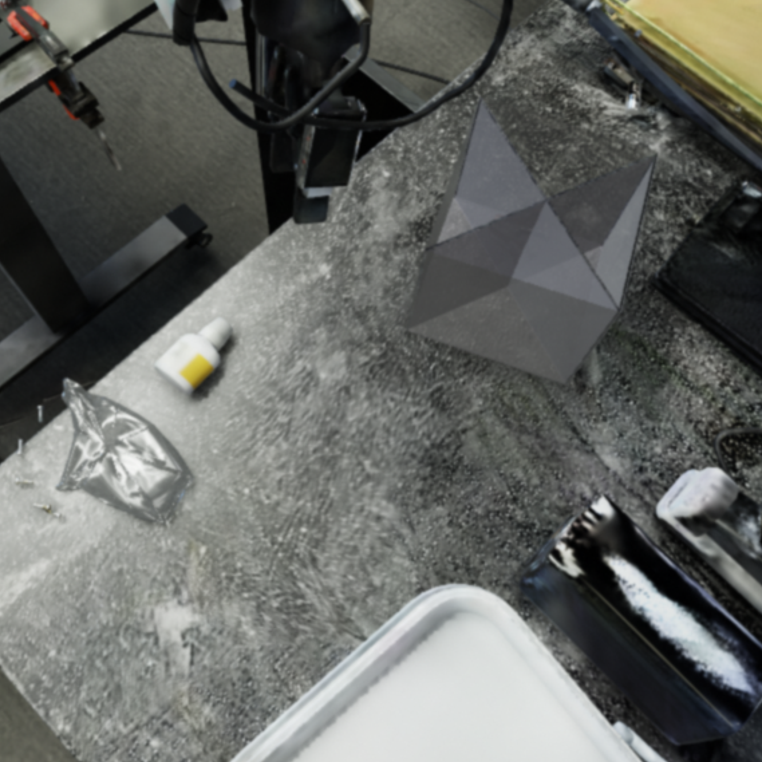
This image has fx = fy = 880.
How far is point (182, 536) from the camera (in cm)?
69.9
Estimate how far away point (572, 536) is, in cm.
61.8
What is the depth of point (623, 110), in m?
0.912
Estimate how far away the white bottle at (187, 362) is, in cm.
72.8
